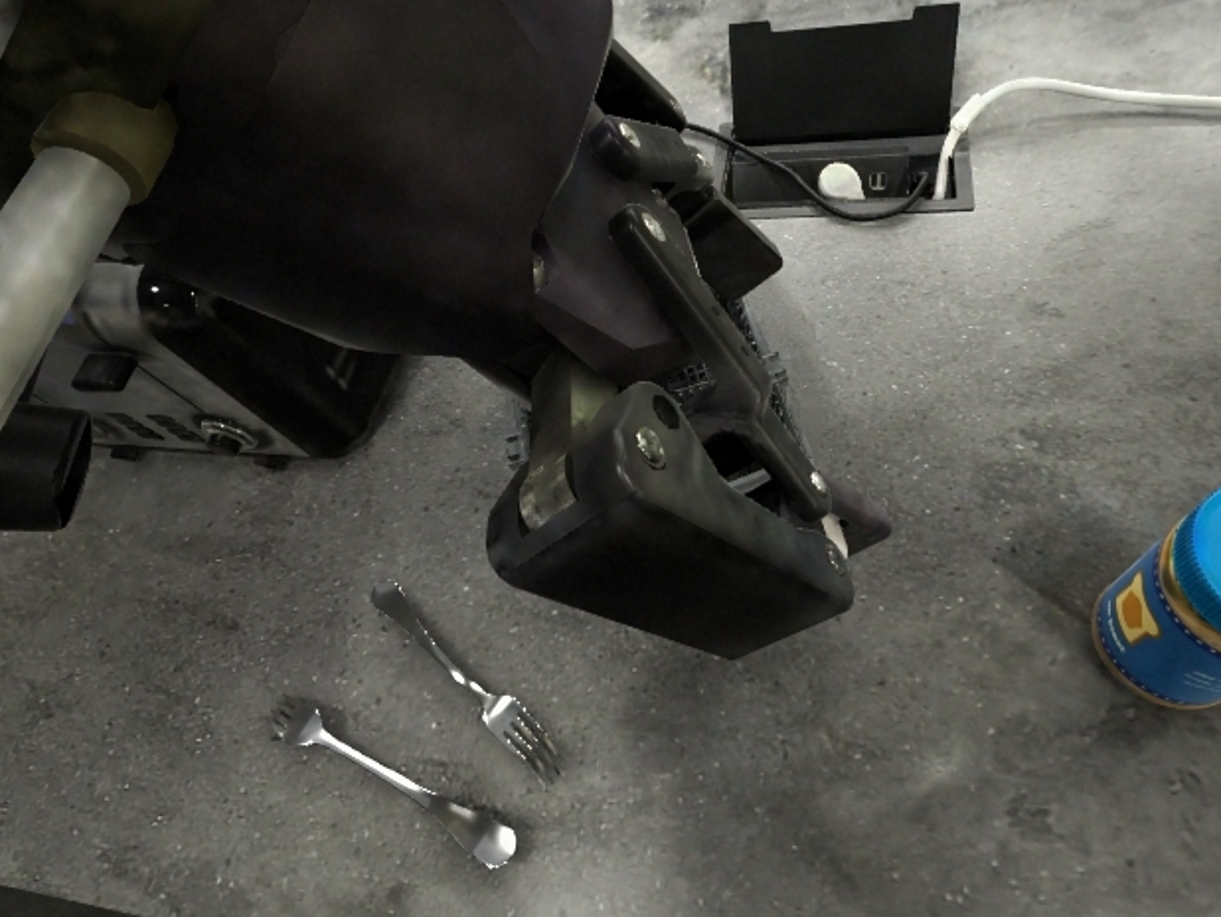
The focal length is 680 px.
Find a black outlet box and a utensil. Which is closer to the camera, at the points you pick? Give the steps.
Black outlet box: at (830, 72), depth ≈ 62.4 cm
Utensil: at (386, 589), depth ≈ 47.1 cm
Comparison: 47.1 < 62.4
Closer to the camera: utensil
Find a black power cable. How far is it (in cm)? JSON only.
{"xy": [915, 182], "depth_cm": 60.6}
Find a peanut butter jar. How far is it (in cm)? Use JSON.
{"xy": [1140, 609], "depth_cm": 32.6}
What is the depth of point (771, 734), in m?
0.389
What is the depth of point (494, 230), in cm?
8.7
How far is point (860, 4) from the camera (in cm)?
74.4
